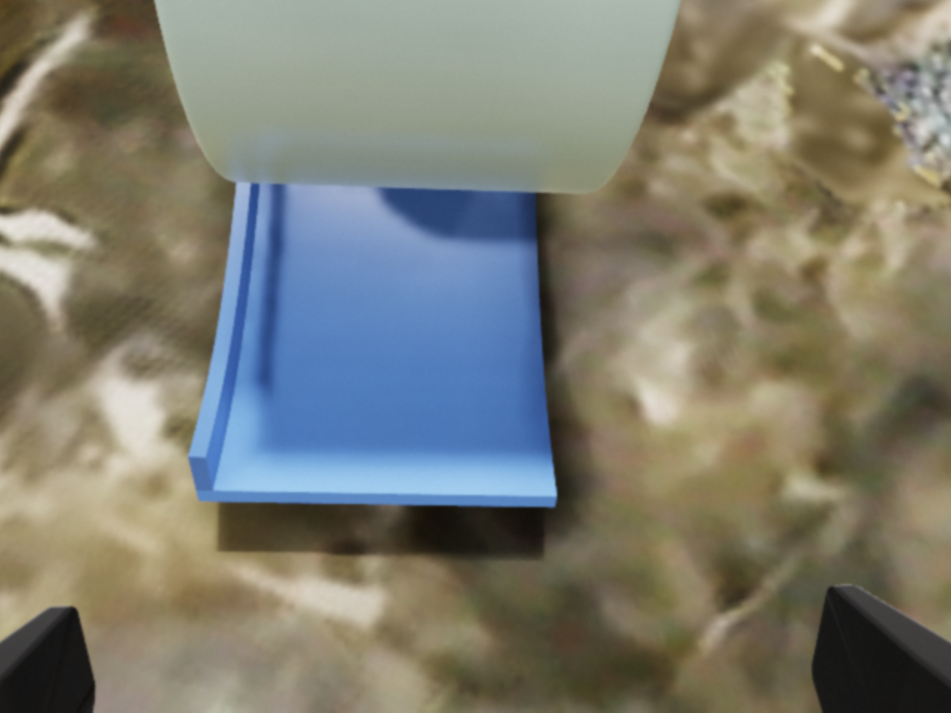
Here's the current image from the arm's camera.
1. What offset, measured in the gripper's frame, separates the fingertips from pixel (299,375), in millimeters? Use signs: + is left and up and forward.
(+23, +6, +51)
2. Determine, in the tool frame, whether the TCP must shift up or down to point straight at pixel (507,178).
up
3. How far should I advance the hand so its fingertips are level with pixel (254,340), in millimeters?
56
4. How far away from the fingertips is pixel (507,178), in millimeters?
54
